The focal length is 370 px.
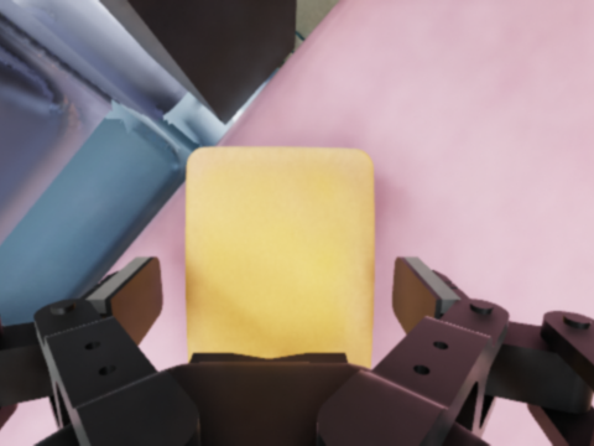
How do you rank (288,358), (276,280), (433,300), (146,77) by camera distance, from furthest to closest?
(146,77) > (276,280) > (433,300) > (288,358)

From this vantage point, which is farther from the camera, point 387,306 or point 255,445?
point 387,306

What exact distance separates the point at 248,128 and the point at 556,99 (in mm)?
141

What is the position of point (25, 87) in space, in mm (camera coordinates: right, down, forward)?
(-191, -95, 252)

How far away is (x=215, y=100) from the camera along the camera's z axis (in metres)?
0.404

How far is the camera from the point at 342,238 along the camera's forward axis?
138 millimetres

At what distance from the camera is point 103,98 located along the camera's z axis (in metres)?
0.314

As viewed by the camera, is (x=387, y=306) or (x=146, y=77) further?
(x=146, y=77)

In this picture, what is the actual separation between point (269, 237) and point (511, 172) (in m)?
0.118

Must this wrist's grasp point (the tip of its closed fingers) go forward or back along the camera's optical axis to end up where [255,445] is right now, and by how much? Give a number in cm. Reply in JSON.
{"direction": "back", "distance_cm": 8.9}

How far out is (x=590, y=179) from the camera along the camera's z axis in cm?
17.3

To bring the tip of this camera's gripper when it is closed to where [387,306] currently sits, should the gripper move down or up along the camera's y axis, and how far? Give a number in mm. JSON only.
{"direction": "down", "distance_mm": 19}

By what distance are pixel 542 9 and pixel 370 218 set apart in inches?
5.09

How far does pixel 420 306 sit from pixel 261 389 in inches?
2.46

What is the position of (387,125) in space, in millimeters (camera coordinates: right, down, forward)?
(41, -44, 169)

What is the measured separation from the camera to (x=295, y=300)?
139 mm

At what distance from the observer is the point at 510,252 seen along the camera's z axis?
0.173m

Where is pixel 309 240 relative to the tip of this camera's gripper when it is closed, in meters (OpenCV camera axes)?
(0.012, -0.013, -0.002)

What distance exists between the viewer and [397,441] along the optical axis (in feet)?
0.138

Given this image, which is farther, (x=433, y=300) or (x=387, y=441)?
(x=433, y=300)

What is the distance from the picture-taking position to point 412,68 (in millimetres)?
169

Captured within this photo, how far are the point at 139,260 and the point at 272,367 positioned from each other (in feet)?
0.244

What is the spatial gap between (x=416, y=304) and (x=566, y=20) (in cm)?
15.5

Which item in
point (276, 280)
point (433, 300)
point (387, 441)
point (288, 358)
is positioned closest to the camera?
point (387, 441)

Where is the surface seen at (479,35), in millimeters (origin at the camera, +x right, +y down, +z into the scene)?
(82, -85, 169)

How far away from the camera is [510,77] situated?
0.170 meters

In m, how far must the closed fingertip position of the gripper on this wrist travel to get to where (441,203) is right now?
0.085
